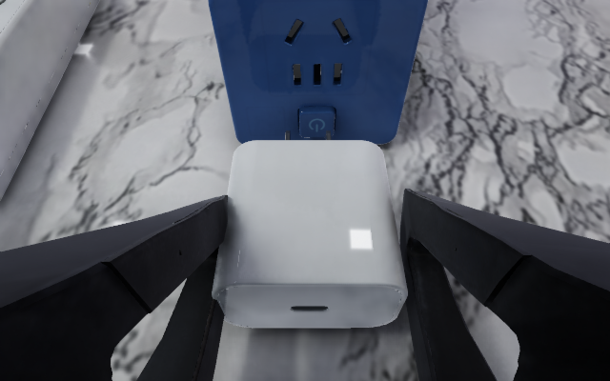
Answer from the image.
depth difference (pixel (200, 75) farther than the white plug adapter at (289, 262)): 95 mm
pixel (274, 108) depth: 131 mm
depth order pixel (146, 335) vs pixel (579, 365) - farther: pixel (146, 335)
